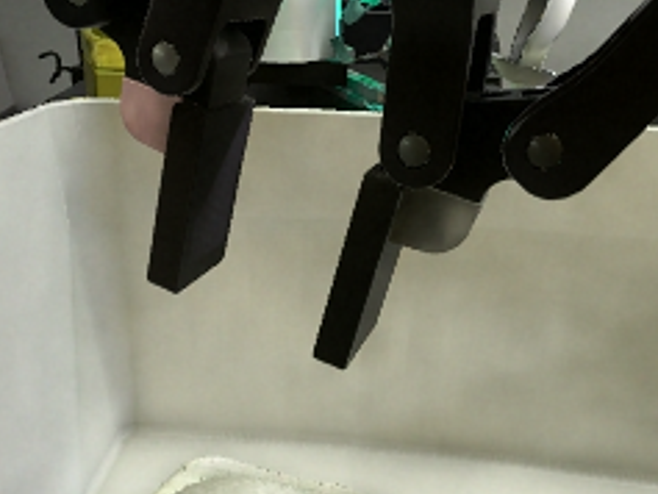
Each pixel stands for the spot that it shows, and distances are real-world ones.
Let me check the distance from the point at (4,359) to the point at (406,240). No need to be exact. Answer in a sentence.
They're about 19 cm apart.

What's farther from the viewpoint: the point at (73,104) or the point at (195,81)? Answer in a sentence.
The point at (73,104) is deeper.

What's the front-to-back distance from the point at (406,240) to the point at (23,395), relative to the camera? No need to be exact. Answer in a sentence.
That's about 14 cm.

Nearer to camera: the point at (4,359), or the point at (306,290)? Answer in a sentence.
The closer one is the point at (4,359).

Please determine how far apart the point at (123,295) and the point at (306,290) are. No need to be exact. Tell me briefly.
Straight line: 9 cm.

Range to the point at (123,295)? No need to be exact. Tell me briefly.
Roughly 32 cm from the viewpoint.

Straight-line distance, the point at (73,104) to the point at (195,81)? No need to be exact. Answer in a sentence.
It comes to 20 cm.

